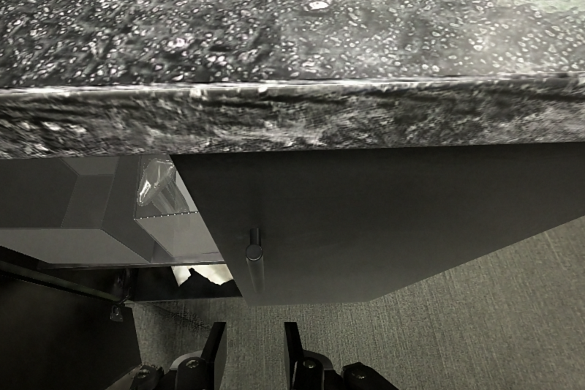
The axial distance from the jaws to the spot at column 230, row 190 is 13 millimetres.
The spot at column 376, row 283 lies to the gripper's right.
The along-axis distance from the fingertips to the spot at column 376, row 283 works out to 347 millimetres.
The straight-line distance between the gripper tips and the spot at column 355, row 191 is 105 millimetres.
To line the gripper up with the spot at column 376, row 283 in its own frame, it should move 196 millimetres to the right and 84 millimetres down.
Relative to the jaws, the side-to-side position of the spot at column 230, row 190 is 15 millimetres to the left.
